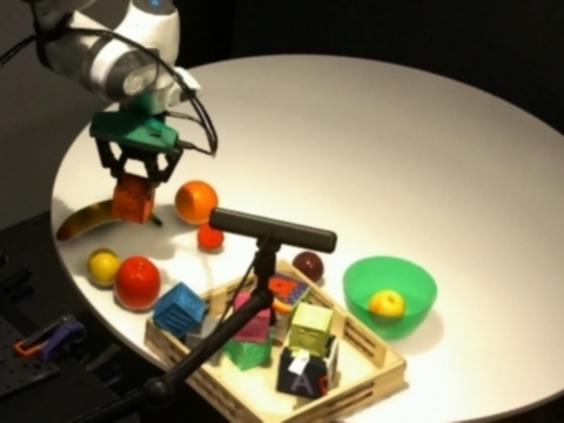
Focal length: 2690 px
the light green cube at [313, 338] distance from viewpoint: 4.1 m
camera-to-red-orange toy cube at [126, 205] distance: 4.3 m
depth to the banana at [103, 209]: 4.4 m
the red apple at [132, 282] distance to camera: 4.2 m
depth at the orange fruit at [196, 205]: 4.4 m
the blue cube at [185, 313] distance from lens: 4.1 m
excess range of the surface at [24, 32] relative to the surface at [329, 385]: 1.2 m
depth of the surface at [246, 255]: 4.4 m
